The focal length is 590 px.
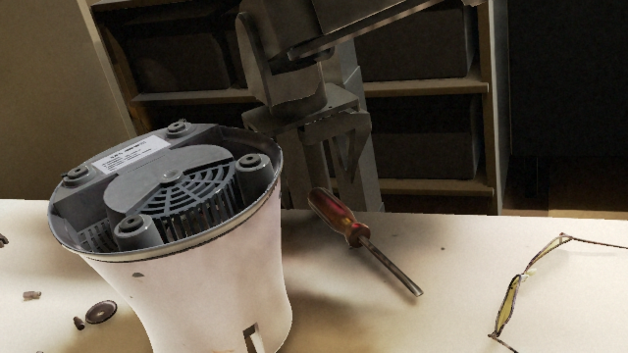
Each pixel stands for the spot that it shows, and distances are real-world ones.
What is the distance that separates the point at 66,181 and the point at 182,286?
0.137 metres

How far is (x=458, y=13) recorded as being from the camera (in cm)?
160.4

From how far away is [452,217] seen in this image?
1.907ft

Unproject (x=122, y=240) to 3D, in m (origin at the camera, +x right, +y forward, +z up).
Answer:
(-0.119, 0.364, -0.040)

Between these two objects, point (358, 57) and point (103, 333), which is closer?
point (103, 333)

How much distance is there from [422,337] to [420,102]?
1450mm

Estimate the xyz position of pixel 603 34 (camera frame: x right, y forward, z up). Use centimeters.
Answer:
(75.2, 151.7, 36.8)

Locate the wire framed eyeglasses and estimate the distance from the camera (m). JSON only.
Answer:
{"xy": [506, 313], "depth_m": 0.436}

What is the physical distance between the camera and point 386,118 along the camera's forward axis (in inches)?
72.85

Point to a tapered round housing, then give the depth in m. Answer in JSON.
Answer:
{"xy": [237, 269], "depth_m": 0.393}

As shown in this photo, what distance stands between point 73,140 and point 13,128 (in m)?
0.255

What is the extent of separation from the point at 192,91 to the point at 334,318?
169.2 cm

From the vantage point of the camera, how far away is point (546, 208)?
1946 mm

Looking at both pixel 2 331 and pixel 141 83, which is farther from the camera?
pixel 141 83

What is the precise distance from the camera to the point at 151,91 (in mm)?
2118

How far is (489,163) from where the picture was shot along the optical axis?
177.8 centimetres

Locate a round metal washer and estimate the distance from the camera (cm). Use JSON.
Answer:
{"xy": [92, 311], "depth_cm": 56.0}

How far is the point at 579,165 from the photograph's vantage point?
6.940 feet

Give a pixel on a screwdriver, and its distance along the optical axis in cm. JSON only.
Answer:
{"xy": [344, 226], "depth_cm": 56.8}

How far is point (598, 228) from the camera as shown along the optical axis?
52.4 centimetres
